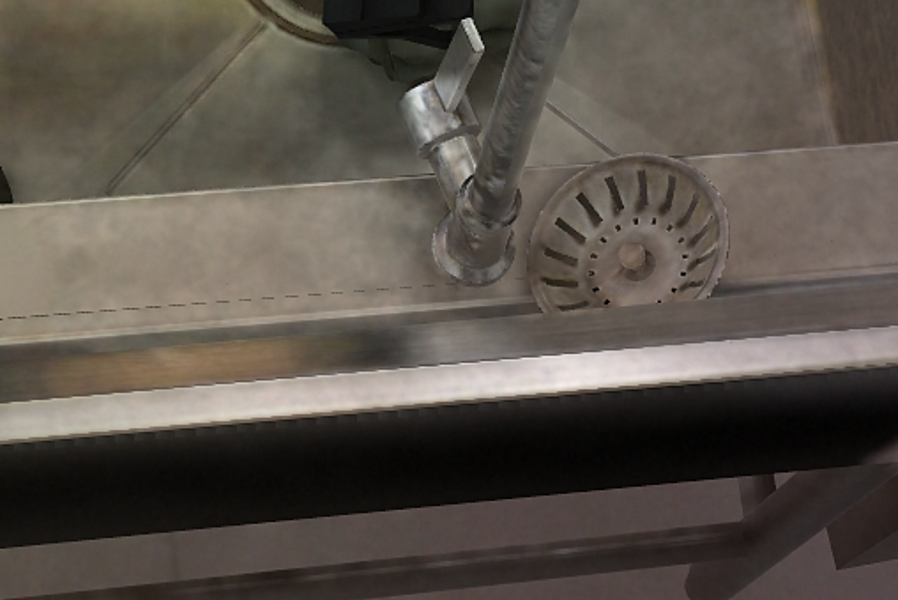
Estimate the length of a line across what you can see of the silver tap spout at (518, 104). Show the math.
Physical size ≈ 1.6 cm
Edge pixels: (496, 97), (542, 112)
Size in pixels = √((542 - 496)² + (112 - 97)²) = 48 px
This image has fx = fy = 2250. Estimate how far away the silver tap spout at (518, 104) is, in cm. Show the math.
Depth = focal length · physical size / size in pixels = 2250 · 1.6 / 48 = 75.0 cm
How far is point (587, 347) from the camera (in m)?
0.753
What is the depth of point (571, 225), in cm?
89.6
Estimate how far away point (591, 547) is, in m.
1.465
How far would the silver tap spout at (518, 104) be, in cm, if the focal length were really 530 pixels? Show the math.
Depth = focal length · physical size / size in pixels = 530 · 1.6 / 48 = 17.7 cm
